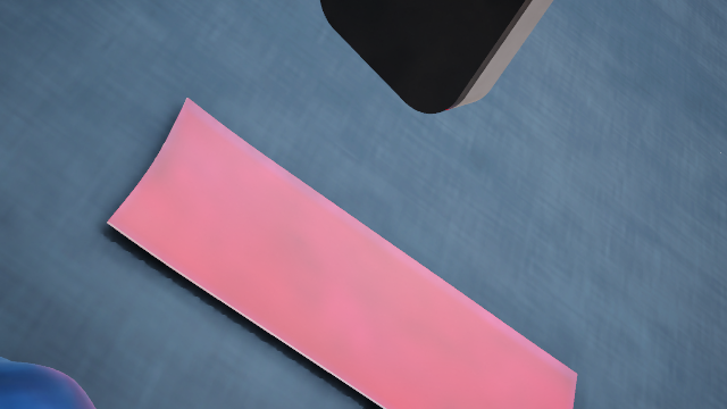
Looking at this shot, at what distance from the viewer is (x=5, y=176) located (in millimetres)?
234

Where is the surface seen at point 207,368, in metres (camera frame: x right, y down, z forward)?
(-0.029, 0.030, 0.235)

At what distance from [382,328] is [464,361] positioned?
0.071 ft

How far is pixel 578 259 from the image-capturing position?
13.14 inches

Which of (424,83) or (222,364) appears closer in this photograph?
(424,83)

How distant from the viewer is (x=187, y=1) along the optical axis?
0.300m

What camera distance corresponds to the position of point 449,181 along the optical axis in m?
0.320

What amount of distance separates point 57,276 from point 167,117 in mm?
55

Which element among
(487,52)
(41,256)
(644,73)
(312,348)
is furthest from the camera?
(644,73)

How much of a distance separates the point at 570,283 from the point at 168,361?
129 millimetres

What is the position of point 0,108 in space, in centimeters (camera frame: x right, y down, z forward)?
(-6.9, -1.8, 24.4)

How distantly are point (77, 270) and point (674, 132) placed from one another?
9.52 inches

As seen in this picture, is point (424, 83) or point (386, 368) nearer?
point (424, 83)

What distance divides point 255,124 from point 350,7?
147mm

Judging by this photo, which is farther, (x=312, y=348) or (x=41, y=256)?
(x=312, y=348)

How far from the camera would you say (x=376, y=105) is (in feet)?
1.054

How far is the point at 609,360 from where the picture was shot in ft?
1.030

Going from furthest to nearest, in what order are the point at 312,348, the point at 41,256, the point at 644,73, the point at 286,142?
the point at 644,73
the point at 286,142
the point at 312,348
the point at 41,256

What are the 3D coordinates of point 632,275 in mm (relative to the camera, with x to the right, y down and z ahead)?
(72, 19, 345)

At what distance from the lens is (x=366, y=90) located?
12.70 inches

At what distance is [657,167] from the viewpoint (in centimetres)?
39.3

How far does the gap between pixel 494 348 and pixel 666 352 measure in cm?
6.8

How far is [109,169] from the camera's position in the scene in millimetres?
251
